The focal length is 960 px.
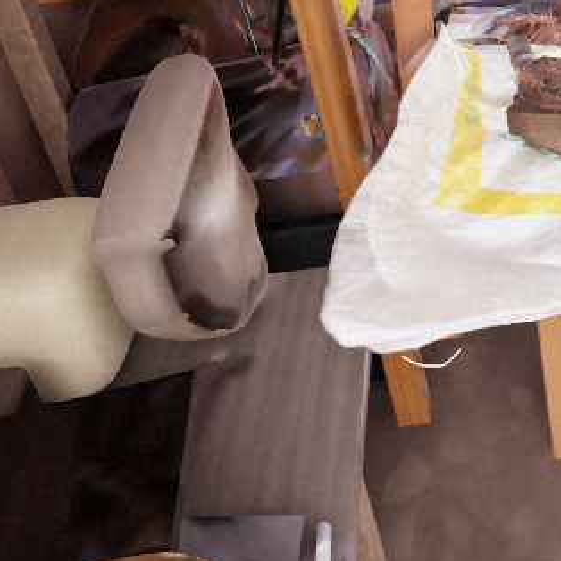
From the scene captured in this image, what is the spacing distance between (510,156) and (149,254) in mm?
389

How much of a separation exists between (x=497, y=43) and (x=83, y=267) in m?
0.644

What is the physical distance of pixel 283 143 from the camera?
3.291 ft

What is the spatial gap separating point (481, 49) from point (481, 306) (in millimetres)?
627

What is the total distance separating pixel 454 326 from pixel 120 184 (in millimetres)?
292

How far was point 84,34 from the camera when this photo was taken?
1266 mm

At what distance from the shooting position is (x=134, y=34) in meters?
1.210

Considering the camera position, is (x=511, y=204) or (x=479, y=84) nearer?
(x=511, y=204)

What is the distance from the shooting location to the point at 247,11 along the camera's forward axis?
1.374m

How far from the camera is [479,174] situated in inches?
35.35

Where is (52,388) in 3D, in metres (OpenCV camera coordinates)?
(-0.195, 0.093, 0.830)

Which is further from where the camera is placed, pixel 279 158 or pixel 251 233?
pixel 279 158

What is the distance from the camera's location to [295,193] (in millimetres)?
1035

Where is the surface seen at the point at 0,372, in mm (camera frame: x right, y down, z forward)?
(-216, 71, 748)

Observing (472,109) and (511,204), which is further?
(472,109)

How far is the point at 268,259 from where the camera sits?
1.108 metres

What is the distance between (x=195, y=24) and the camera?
1228mm
